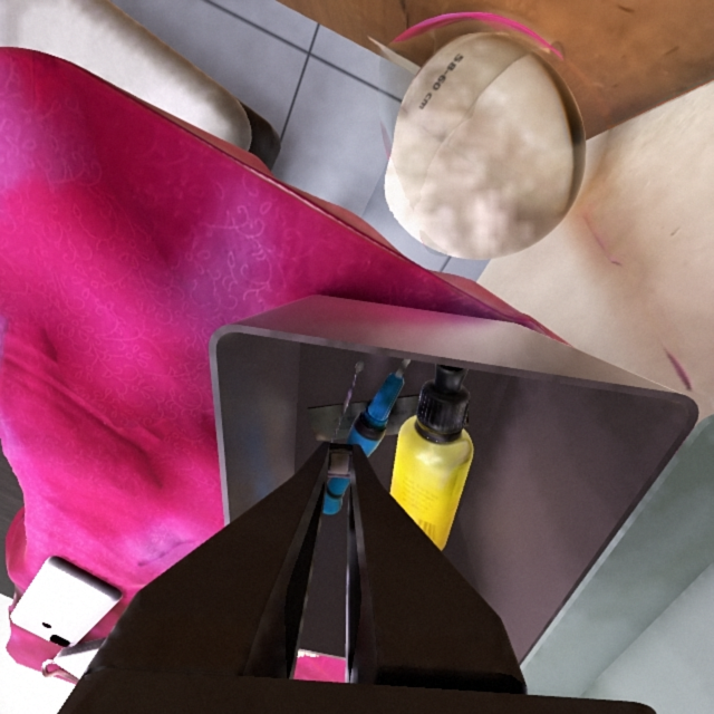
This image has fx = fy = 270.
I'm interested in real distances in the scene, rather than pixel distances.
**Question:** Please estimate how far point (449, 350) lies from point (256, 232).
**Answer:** 108 mm.

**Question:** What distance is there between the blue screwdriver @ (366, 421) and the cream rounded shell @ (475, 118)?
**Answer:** 300 mm.

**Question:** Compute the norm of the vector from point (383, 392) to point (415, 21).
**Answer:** 491 mm.

